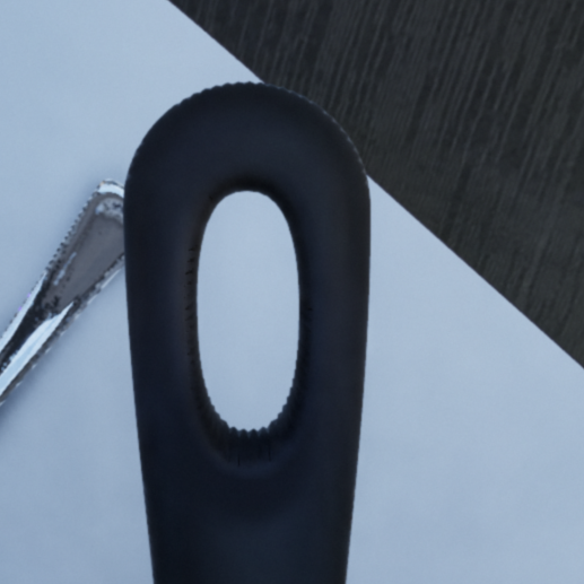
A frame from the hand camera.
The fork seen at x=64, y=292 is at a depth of 0.214 m.
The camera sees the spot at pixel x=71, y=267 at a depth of 0.213 m.
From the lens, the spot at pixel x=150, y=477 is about 0.100 m away.
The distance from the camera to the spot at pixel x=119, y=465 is 0.226 m.
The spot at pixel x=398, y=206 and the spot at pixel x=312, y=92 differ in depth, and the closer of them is the spot at pixel x=398, y=206.
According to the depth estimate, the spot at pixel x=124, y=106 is 0.209 m from the camera.
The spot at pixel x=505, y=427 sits 0.230 m from the camera.
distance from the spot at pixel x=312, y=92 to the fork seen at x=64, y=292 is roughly 0.639 m
